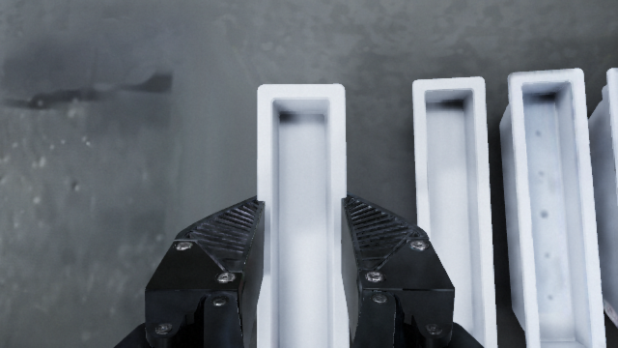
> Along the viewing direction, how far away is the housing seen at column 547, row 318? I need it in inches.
9.3 inches
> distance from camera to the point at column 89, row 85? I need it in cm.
29.8 centimetres
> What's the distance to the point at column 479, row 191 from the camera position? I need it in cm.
22.8 centimetres
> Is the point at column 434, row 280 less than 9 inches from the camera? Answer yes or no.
yes
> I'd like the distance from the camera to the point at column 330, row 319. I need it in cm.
18.8 centimetres
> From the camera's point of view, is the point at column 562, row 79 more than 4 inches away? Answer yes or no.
yes
